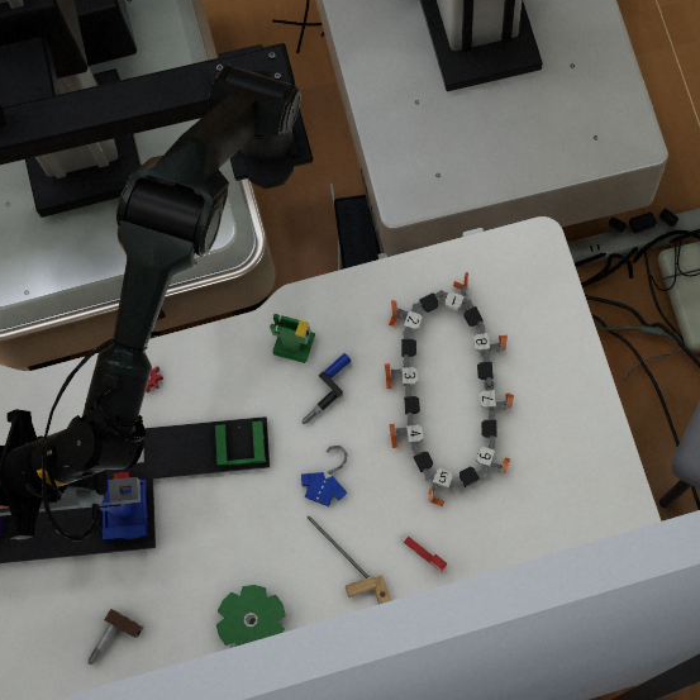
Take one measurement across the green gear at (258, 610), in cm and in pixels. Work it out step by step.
Actual size ≈ 8.4 cm
Edges: (217, 622), (282, 603)
Size in the image = √((282 − 217)² + (622 − 603)²) = 68 px
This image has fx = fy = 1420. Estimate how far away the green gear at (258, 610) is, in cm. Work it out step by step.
Depth = focal length × actual size ÷ size in the image = 1420 × 8.4 ÷ 68 = 175.4 cm
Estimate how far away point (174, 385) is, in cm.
190.8
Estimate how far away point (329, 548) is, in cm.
184.3
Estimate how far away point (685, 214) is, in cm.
275.6
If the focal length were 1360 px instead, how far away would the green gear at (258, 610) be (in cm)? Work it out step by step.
Depth = focal length × actual size ÷ size in the image = 1360 × 8.4 ÷ 68 = 168.0 cm
